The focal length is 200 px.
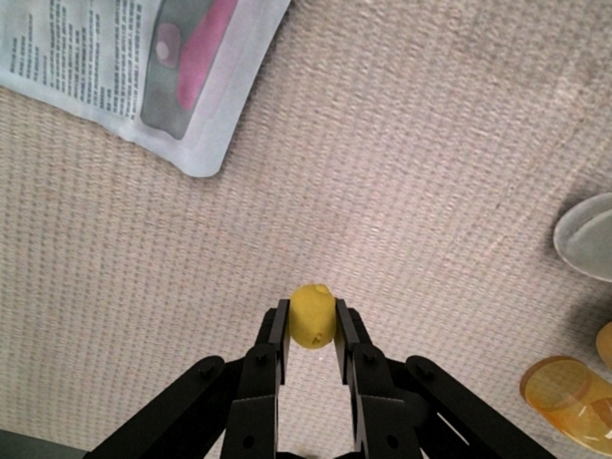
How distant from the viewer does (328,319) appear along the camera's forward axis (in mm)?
102

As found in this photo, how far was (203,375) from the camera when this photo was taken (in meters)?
0.07

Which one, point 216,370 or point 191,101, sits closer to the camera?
point 216,370

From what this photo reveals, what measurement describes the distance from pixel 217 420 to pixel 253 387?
0.071 ft

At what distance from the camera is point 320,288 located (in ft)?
0.37

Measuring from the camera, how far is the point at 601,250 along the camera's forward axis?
184mm

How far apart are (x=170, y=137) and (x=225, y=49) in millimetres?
73

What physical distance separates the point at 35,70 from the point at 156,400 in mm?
246

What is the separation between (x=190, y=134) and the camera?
0.15 m

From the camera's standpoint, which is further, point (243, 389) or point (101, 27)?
point (101, 27)

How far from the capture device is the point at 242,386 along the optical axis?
0.212 ft

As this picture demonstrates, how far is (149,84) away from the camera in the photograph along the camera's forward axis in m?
0.14

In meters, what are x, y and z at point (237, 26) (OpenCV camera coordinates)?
(-0.047, -0.140, 0.137)

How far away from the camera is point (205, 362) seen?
72 millimetres

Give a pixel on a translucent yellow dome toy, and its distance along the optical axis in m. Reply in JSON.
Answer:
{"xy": [572, 385], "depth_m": 0.193}

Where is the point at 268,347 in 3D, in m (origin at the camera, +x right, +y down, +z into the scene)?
(-0.015, 0.048, 0.080)

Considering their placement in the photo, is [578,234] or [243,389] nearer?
[243,389]

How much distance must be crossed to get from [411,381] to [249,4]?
22.9 centimetres

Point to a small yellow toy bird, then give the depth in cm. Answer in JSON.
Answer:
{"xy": [310, 315], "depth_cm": 10.2}
